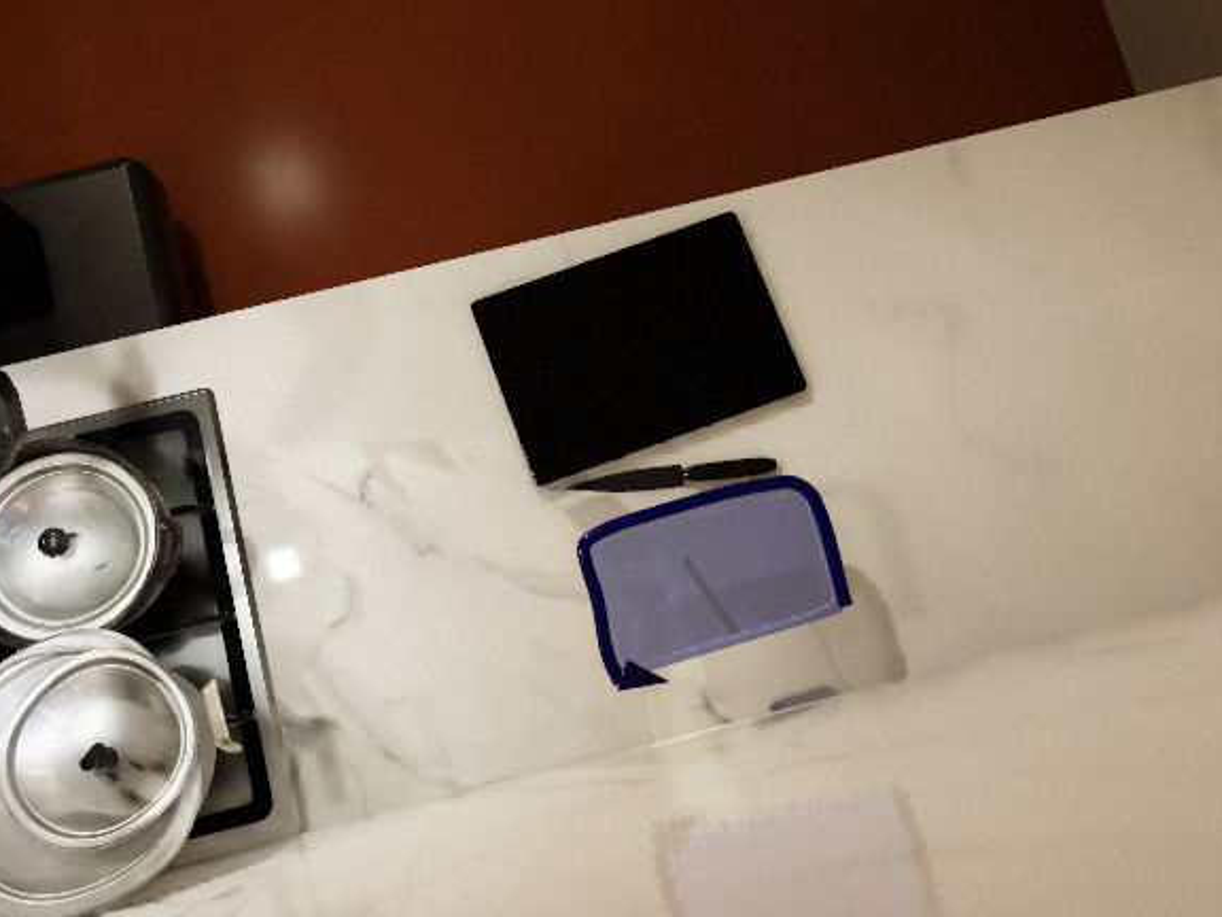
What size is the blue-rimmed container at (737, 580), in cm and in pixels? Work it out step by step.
Physical size ≈ 26.4 cm
Edge pixels: (594, 614), (837, 541)
Size in the image = √((837 - 594)² + (614 - 541)²) = 254 px
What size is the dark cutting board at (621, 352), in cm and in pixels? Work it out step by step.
Physical size ≈ 32.9 cm
Edge pixels: (503, 395), (771, 298)
Size in the image = √((771 - 503)² + (395 - 298)²) = 285 px
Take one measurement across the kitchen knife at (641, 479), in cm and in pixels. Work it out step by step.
Physical size ≈ 23.8 cm
Edge pixels: (564, 488), (776, 465)
Size in the image = √((776 - 564)² + (488 - 465)²) = 213 px
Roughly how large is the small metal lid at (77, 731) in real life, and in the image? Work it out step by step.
Physical size ≈ 16.4 cm
Edge pixels: (33, 687), (159, 814)
Size in the image = √((159 - 33)² + (814 - 687)²) = 179 px
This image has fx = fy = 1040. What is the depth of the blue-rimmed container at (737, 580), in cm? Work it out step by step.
Distance = focal length × physical size / size in the image = 1040 × 26.4 / 254 = 108.1 cm
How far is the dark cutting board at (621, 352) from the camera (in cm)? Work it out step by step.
Distance = focal length × physical size / size in the image = 1040 × 32.9 / 285 = 120.1 cm
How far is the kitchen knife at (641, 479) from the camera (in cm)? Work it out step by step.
Distance = focal length × physical size / size in the image = 1040 × 23.8 / 213 = 116.2 cm
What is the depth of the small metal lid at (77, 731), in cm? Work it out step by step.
Distance = focal length × physical size / size in the image = 1040 × 16.4 / 179 = 95.3 cm
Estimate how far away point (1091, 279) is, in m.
1.211
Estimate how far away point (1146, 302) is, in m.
1.206
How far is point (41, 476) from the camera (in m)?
1.075
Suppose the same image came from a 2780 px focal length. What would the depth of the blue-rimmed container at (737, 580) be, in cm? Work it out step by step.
Distance = focal length × physical size / size in the image = 2780 × 26.4 / 254 = 288.9 cm
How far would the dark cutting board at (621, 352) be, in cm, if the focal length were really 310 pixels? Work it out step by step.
Distance = focal length × physical size / size in the image = 310 × 32.9 / 285 = 35.8 cm
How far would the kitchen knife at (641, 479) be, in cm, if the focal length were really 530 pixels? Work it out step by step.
Distance = focal length × physical size / size in the image = 530 × 23.8 / 213 = 59.2 cm
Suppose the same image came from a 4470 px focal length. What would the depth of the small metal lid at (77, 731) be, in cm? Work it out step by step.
Distance = focal length × physical size / size in the image = 4470 × 16.4 / 179 = 409.5 cm
